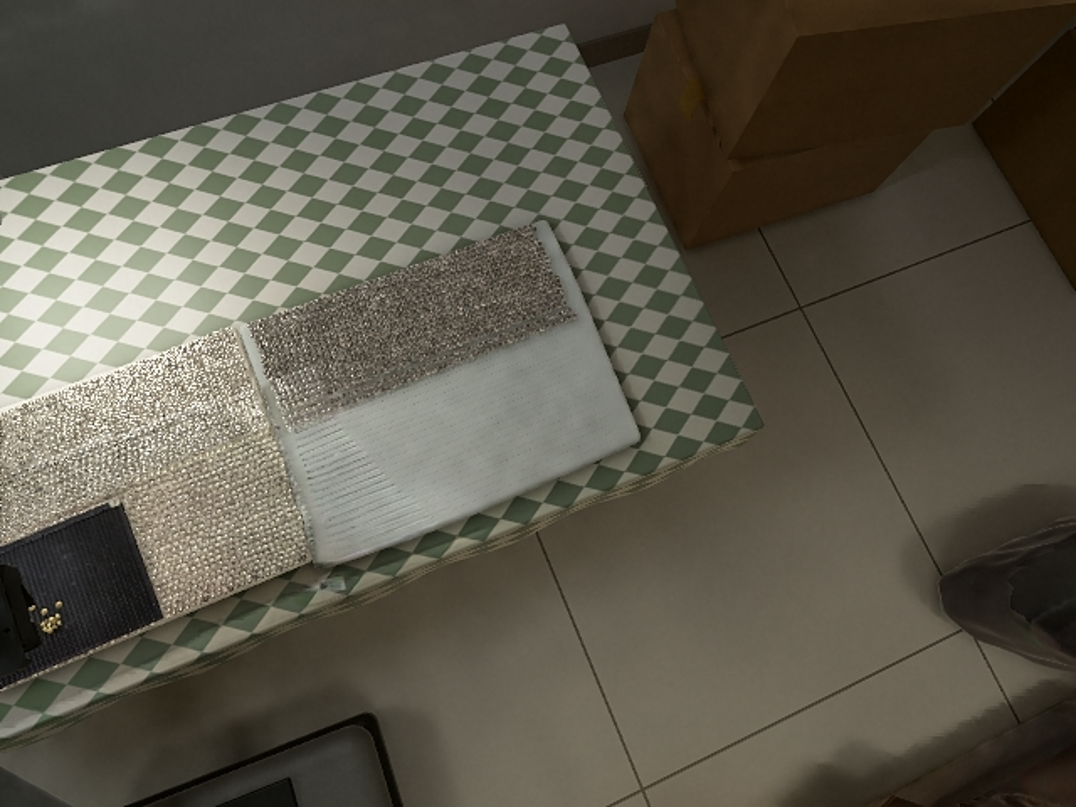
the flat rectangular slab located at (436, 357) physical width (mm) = 410
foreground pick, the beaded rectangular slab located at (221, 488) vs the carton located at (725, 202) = beaded rectangular slab
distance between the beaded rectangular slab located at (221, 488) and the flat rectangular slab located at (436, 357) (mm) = 290
